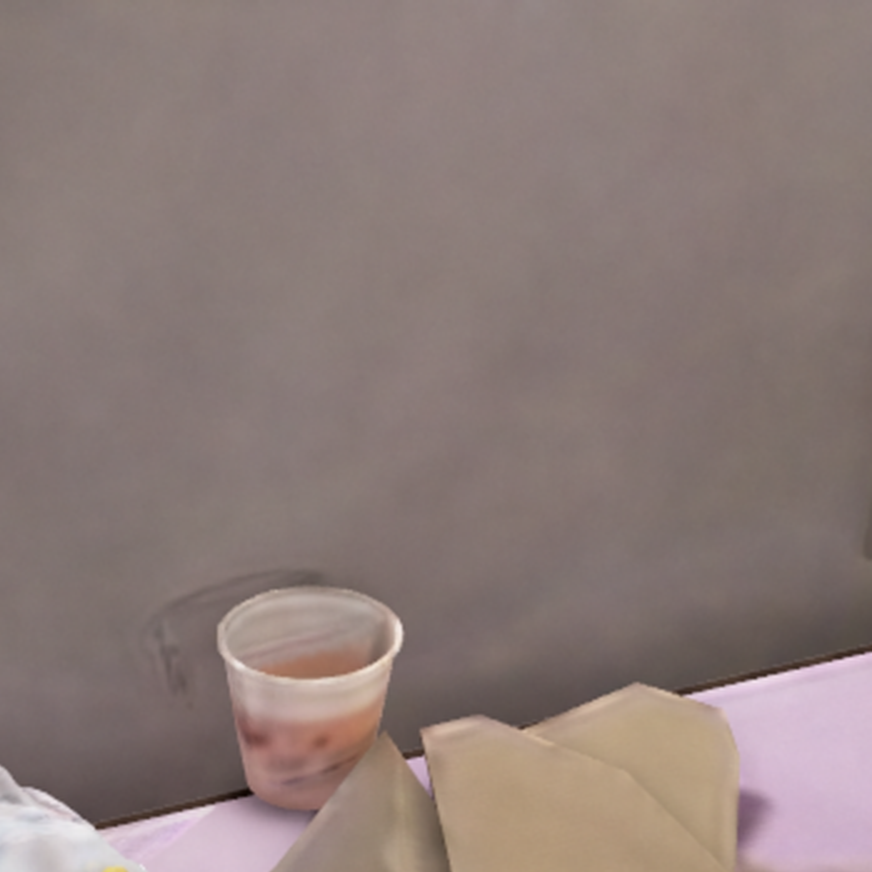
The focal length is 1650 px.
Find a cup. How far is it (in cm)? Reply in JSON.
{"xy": [293, 705], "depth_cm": 62.4}
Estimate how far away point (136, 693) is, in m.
0.691
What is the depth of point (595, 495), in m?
0.740
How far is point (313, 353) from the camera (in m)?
0.653
